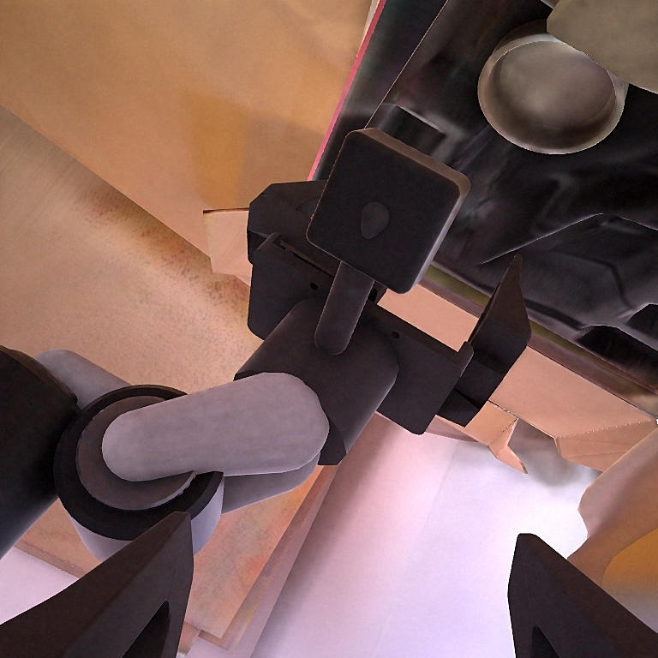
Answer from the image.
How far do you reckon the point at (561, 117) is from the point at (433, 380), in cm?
21.4 centimetres.
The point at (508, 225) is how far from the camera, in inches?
18.7 inches.
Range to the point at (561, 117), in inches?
15.3 inches.
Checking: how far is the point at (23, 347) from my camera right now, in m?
0.950 metres.
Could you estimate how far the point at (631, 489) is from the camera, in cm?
15.0 centimetres.
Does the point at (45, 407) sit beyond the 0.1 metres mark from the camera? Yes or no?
Yes.
